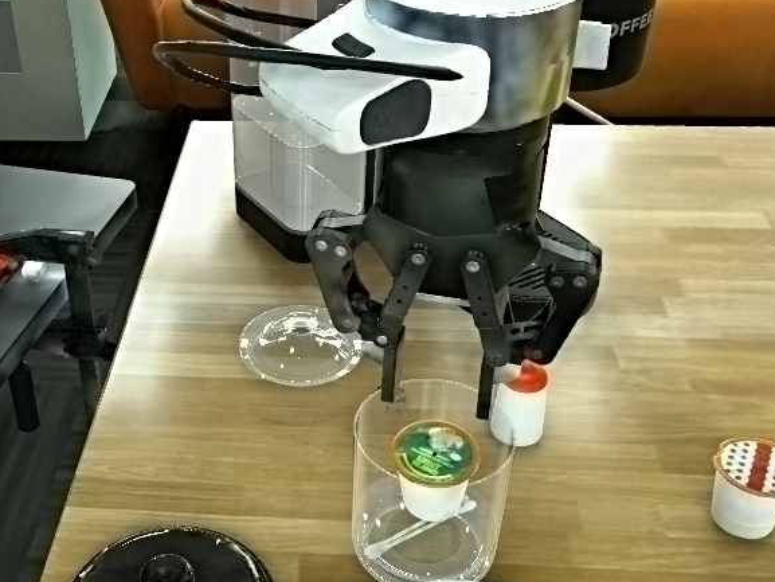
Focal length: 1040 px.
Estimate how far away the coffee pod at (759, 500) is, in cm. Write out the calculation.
Physical span ≈ 5.9 cm
Edges: (758, 537), (761, 438)
Apparent span = √((761 − 758)² + (537 − 438)²) = 99 px
Distance = focal length × physical span ÷ apparent span = 1040 × 5.9 ÷ 99 = 62.0 cm
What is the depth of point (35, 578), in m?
1.563
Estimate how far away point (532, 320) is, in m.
0.525
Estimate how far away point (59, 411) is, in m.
1.868
